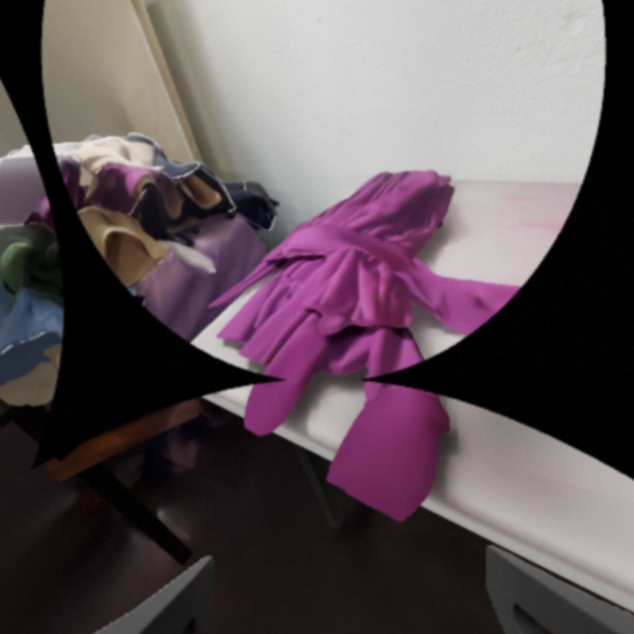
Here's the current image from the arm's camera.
(1) Given the blue fabric near (x=32, y=327) and the fabric offcuts near (x=126, y=192), return the one closer to the camera. Tell me briefly.
Solution: Going with the blue fabric.
(2) what is distance between the purple fabric garment near (x=283, y=350) and the spot at (x=337, y=290)
Tell me briefly.
Solution: approx 8.6 cm
(3) At what distance from the camera does the purple fabric garment near (x=283, y=350) appear? Tell me briefly.
Solution: Roughly 31.3 cm from the viewpoint.
